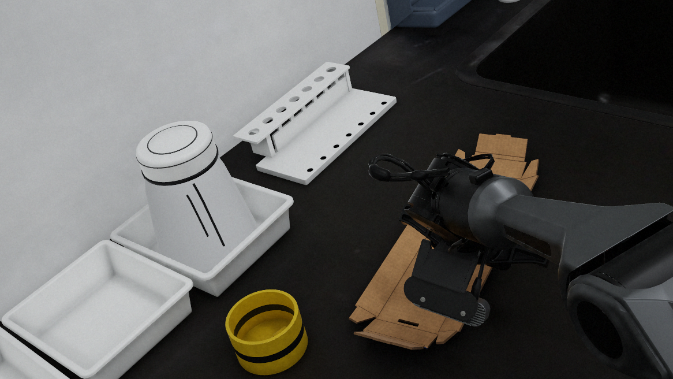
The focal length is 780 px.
viewer distance to the white bin at (103, 289): 102 cm
the white container at (168, 145) depth estimate: 94 cm
distance from camera to the pot at (254, 338): 89 cm
the white test tube rack at (297, 147) observed depth: 119 cm
sensor-to-pixel (483, 42) distance: 137 cm
